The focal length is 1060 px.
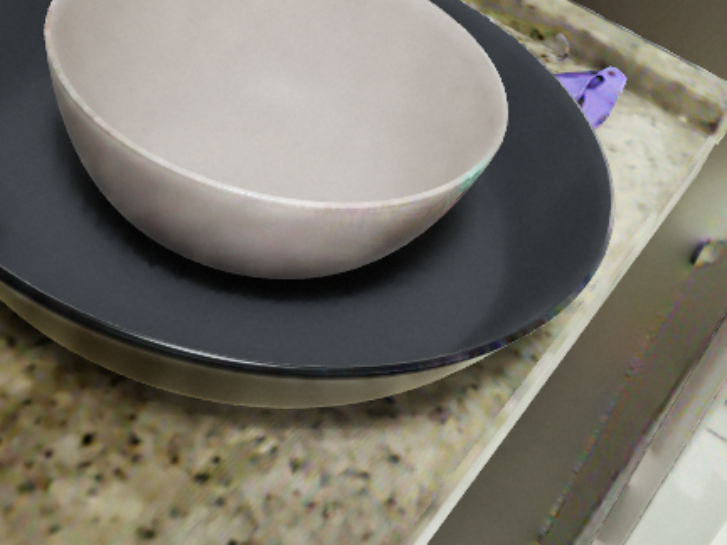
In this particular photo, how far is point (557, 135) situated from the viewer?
389 mm

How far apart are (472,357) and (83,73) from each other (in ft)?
0.535

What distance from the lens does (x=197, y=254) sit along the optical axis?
31.0 cm

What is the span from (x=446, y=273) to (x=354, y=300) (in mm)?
39

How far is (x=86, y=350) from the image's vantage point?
0.281 metres

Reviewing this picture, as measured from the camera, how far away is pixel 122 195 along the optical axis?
0.301 m

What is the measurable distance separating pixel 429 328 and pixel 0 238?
0.137 metres

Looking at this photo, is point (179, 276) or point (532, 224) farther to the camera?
point (532, 224)

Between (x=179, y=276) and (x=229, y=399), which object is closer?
(x=229, y=399)

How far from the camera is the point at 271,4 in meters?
0.392

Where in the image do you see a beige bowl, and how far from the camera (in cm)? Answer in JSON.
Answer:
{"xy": [334, 123], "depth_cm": 39.8}

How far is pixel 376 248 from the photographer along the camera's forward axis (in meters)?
0.310

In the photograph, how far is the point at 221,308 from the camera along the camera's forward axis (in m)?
0.325

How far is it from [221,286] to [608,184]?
134 mm

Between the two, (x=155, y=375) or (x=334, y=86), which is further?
(x=334, y=86)

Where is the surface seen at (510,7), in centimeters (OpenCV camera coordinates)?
(7.2, -12.9, 50.7)

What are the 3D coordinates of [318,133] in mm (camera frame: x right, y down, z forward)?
(-17, -52, 396)

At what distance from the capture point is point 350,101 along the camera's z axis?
39.8cm
